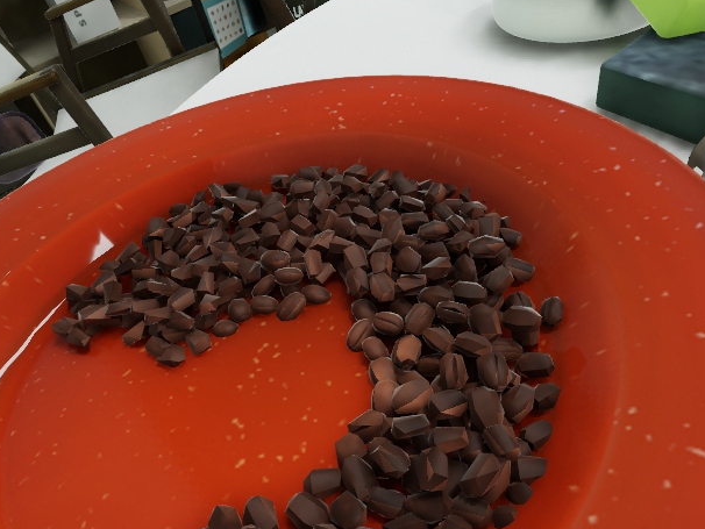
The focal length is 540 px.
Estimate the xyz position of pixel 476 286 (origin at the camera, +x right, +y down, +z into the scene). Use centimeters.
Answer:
(3.4, 0.6, 14.9)

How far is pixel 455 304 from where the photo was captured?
0.144 m

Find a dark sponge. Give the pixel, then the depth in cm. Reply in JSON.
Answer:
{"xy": [677, 76], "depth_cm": 19.6}

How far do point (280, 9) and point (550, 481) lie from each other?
0.992 m

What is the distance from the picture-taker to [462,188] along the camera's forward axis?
0.623 ft

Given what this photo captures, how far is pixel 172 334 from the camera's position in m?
0.166

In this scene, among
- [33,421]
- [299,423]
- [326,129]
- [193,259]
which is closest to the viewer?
[299,423]

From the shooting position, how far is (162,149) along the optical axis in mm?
231

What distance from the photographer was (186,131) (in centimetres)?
23.5

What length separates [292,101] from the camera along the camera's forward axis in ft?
0.773

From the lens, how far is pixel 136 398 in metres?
0.155

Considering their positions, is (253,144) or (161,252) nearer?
(161,252)

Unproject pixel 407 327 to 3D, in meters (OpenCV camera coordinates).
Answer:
(0.015, 0.017, 0.144)

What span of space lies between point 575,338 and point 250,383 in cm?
8.6

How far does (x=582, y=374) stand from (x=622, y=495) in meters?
0.034

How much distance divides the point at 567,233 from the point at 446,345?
5.1cm

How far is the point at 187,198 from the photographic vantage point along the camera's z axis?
0.223 metres

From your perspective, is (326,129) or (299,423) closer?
(299,423)
